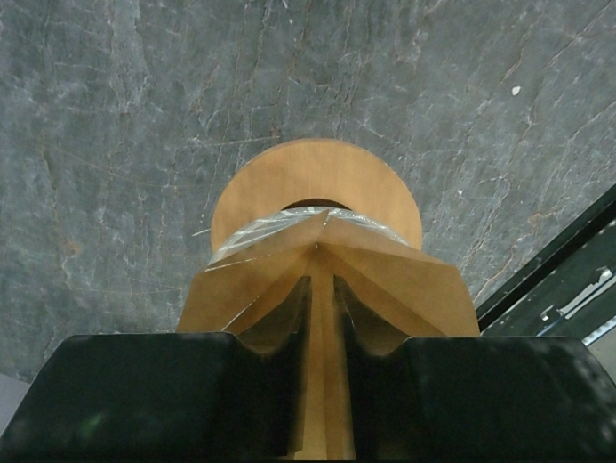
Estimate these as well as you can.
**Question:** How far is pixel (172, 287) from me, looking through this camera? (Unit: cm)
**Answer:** 36.8cm.

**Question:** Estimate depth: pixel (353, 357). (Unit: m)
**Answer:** 0.077m.

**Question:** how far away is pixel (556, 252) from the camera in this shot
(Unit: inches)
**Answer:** 13.6in.

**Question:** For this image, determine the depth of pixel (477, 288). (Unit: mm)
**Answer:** 355mm.

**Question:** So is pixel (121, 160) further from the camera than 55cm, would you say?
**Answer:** No.

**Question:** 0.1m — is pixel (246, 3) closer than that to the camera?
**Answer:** No.

